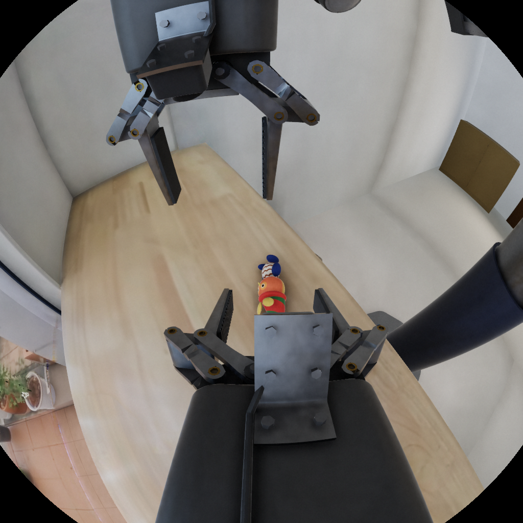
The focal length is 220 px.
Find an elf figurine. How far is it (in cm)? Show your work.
Pixel: (275, 299)
Edges: (258, 284), (283, 284)
Size in the image = 283 - 258 = 25 px
True size ~ 2.9 cm
Depth = focal length * true size / size in the image = 220 * 2.9 / 25 = 25.5 cm
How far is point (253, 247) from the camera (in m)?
0.311
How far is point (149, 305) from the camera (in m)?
0.257
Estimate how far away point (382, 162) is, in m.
1.383
